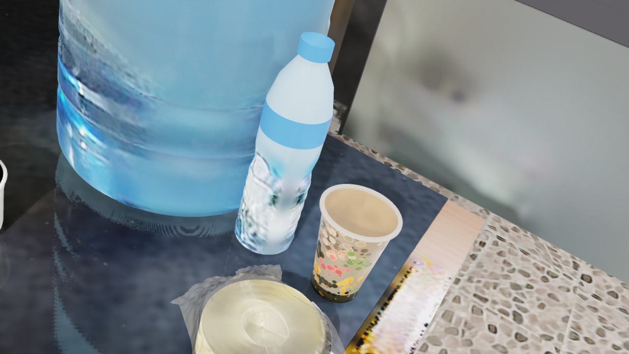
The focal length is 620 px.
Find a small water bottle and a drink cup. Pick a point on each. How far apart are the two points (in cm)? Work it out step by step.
Small water bottle: pixel (270, 204), depth ~ 59.4 cm
Drink cup: pixel (367, 229), depth ~ 55.5 cm
Gap in the image plane ~ 9.2 cm
Depth gap = 59.4 - 55.5 = 3.9 cm
Straight-line distance = sqrt(gap in the image plane**2 + depth gap**2) = sqrt(9.2**2 + 3.9**2) = 10.0 cm
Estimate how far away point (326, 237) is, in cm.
56.9
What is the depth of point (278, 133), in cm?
55.0
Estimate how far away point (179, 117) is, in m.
0.56
